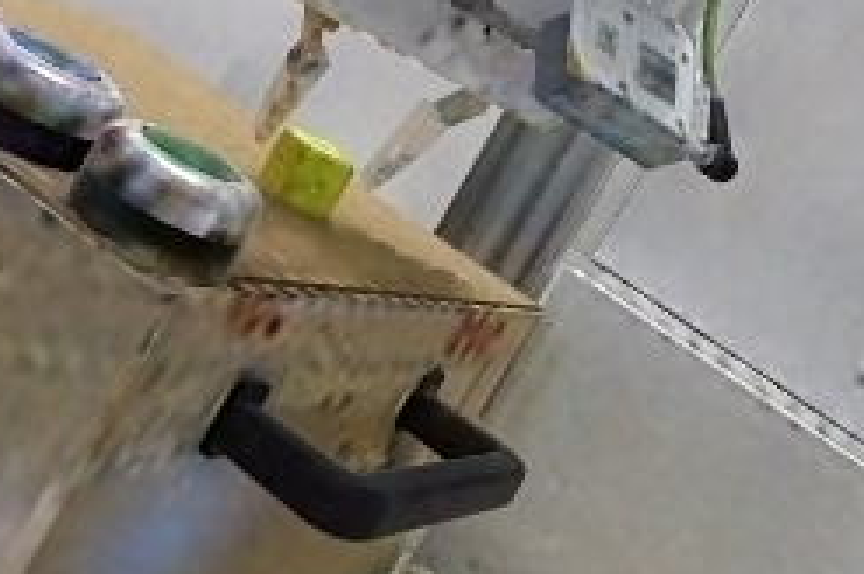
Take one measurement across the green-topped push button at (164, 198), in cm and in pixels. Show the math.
Actual size ≈ 7.0 cm
Edges: (84, 158), (247, 240)
Size in the image = √((247 - 84)² + (240 - 158)²) = 182 px
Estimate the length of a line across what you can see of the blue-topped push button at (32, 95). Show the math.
Actual size ≈ 3.9 cm
Edges: (6, 150), (49, 63)
Size in the image = √((49 - 6)² + (150 - 63)²) = 97 px
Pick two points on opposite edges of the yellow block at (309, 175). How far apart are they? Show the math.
Actual size ≈ 4.7 cm
Edges: (269, 152), (342, 194)
Size in the image = √((342 - 269)² + (194 - 152)²) = 84 px
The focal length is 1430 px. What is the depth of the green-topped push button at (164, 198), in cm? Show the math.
Depth = focal length × actual size / size in the image = 1430 × 7.0 / 182 = 55.0 cm
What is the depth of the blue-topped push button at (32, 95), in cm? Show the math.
Depth = focal length × actual size / size in the image = 1430 × 3.9 / 97 = 57.5 cm
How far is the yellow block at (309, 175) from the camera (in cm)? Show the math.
Depth = focal length × actual size / size in the image = 1430 × 4.7 / 84 = 80.0 cm
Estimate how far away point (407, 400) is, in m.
0.806
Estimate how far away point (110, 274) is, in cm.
53.9
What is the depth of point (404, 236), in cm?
89.4
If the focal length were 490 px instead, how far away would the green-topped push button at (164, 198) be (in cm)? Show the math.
Depth = focal length × actual size / size in the image = 490 × 7.0 / 182 = 18.8 cm
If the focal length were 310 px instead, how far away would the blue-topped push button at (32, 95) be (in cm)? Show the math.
Depth = focal length × actual size / size in the image = 310 × 3.9 / 97 = 12.5 cm
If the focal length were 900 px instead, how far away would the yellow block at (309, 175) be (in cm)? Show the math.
Depth = focal length × actual size / size in the image = 900 × 4.7 / 84 = 50.4 cm
